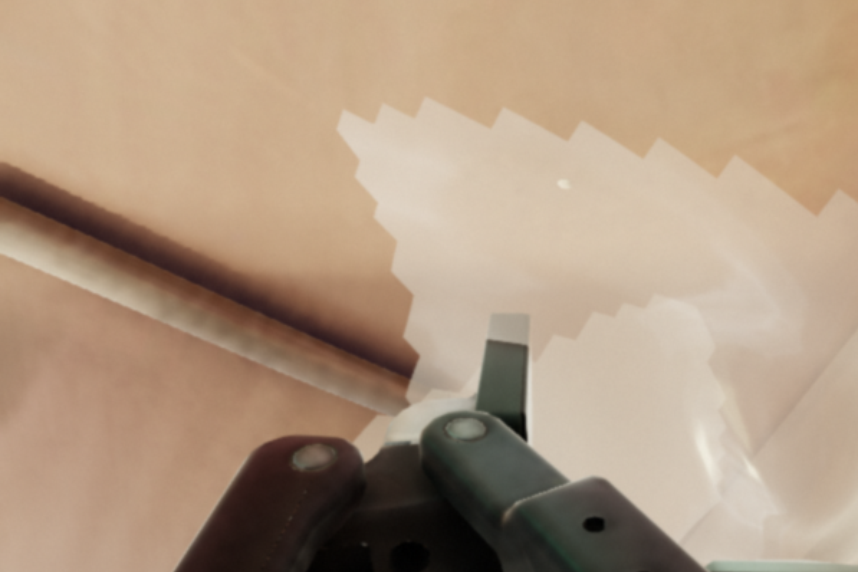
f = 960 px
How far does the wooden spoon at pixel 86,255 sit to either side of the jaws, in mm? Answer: My estimate is 140 millimetres left.
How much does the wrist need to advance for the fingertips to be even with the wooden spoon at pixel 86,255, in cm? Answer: It's 5.8 centimetres.
